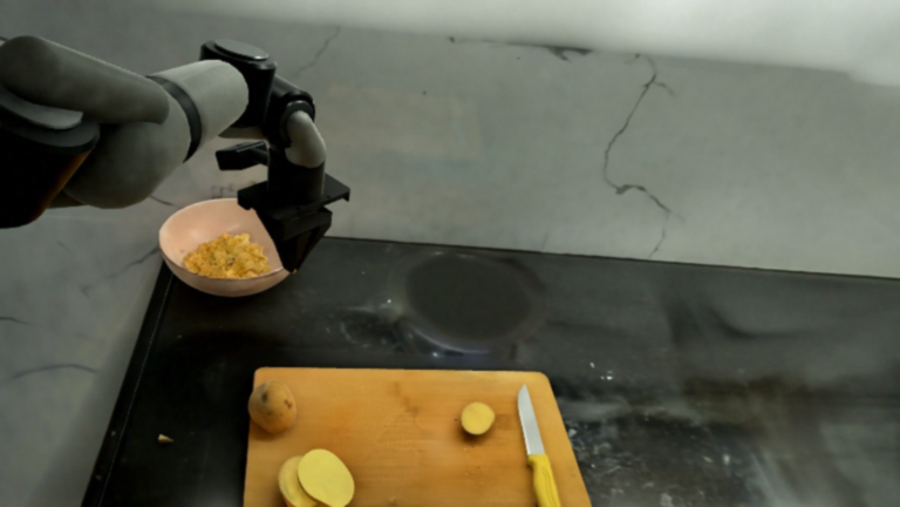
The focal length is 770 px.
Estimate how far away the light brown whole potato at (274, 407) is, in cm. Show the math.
Actual size ≈ 5.3 cm
Edges: (255, 388), (291, 424)
Size in the image = √((291 - 255)² + (424 - 388)²) = 51 px
Depth = focal length × actual size / size in the image = 770 × 5.3 / 51 = 80.0 cm
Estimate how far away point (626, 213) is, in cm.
109.5
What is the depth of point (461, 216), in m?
1.071
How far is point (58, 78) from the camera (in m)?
0.383
